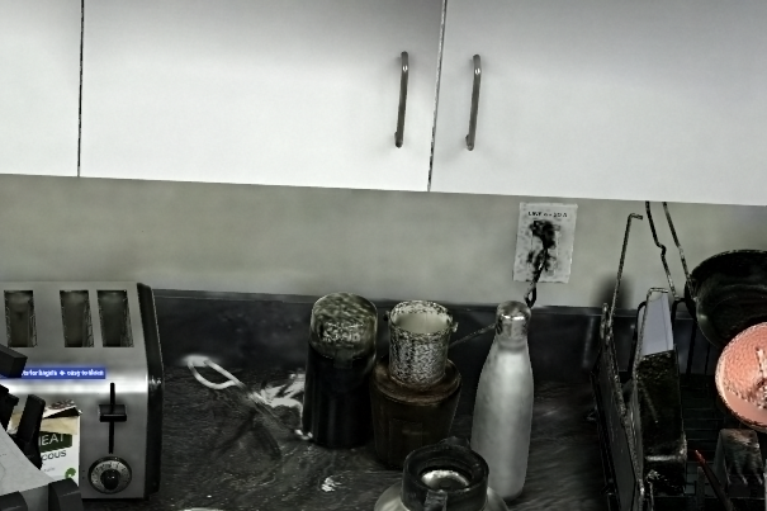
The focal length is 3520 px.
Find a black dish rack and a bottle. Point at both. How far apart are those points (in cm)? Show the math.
Black dish rack: at (611, 455), depth ≈ 433.9 cm
Bottle: at (505, 421), depth ≈ 420.5 cm
Gap in the image plane ≈ 14.7 cm
Depth gap = 433.9 − 420.5 = 13.4 cm
Straight-line distance = √(gap in the image plane² + depth gap²) = √(14.7² + 13.4²) = 19.9 cm
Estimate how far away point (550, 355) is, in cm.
448.5
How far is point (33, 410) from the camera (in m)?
3.965
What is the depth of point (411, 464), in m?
4.061
